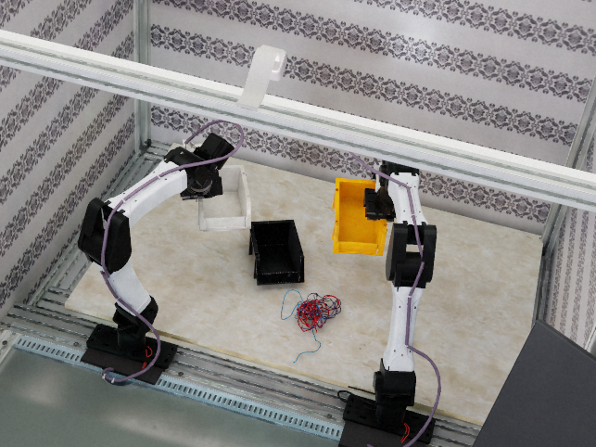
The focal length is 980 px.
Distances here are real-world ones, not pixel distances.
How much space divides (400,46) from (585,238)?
27.52 inches

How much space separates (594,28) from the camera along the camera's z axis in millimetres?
2311

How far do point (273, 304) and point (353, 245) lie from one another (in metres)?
0.26

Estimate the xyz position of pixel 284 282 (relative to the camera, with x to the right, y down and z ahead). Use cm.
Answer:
(-3.4, 14.7, 244.4)

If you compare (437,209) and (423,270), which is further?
(437,209)

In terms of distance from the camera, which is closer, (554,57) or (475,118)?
(554,57)

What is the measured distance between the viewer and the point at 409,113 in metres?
2.61

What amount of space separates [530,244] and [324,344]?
27.97 inches

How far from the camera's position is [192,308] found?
238.9cm

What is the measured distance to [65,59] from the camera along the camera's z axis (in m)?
1.46

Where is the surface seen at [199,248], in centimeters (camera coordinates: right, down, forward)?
(-25.5, 6.4, 255.2)

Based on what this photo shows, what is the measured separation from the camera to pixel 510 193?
267.7cm

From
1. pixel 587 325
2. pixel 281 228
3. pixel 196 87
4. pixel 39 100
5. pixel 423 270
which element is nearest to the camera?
pixel 196 87

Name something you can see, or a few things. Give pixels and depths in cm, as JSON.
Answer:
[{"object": "black bin", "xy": [271, 243], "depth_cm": 257.9}, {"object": "orange bin", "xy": [345, 236], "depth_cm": 238.6}]

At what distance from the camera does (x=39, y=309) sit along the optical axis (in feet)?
7.69

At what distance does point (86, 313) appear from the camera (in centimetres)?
236.4

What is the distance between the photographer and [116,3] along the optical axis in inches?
97.42

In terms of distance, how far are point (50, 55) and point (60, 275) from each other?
1085 mm
